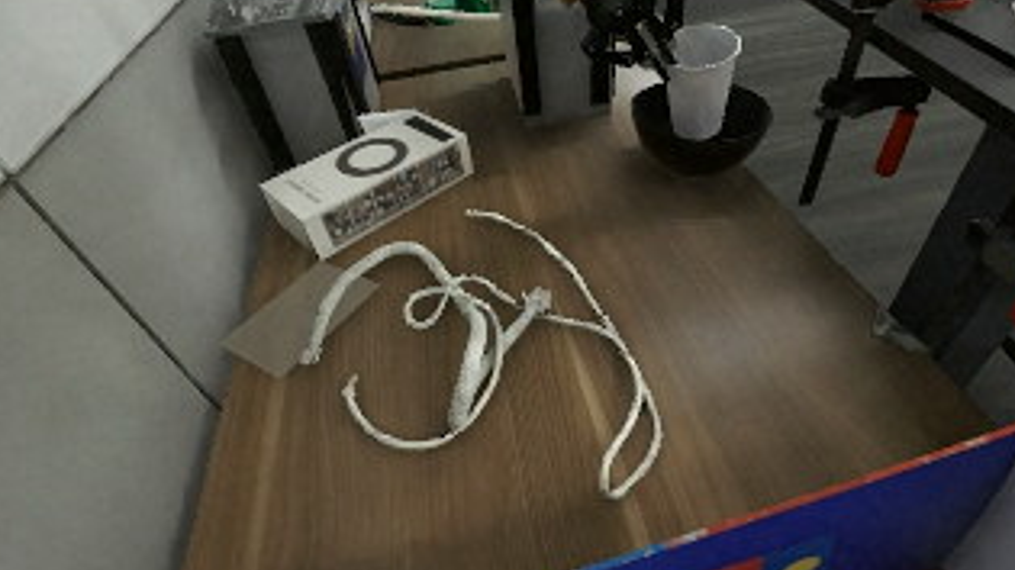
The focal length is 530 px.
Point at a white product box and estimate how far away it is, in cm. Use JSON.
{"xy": [388, 181], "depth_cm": 62.8}
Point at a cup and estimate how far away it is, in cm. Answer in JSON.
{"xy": [704, 82], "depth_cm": 59.9}
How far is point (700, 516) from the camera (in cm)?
37.6
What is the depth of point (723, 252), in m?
0.57
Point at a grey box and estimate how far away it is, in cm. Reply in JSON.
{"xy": [288, 30], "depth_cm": 62.1}
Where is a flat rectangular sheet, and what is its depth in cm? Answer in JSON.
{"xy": [265, 333], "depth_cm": 53.5}
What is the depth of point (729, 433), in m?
0.42
